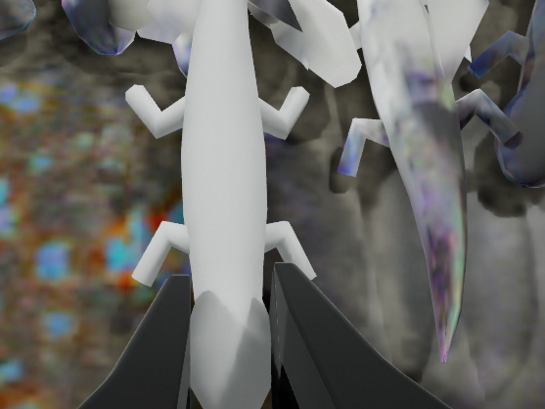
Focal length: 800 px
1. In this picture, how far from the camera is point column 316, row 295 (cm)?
10.0 centimetres
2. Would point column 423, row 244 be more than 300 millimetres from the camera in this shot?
No
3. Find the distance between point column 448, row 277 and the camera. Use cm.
12.3 centimetres
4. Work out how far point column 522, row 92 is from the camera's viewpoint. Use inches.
5.7 inches
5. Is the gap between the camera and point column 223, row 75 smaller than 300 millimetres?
Yes
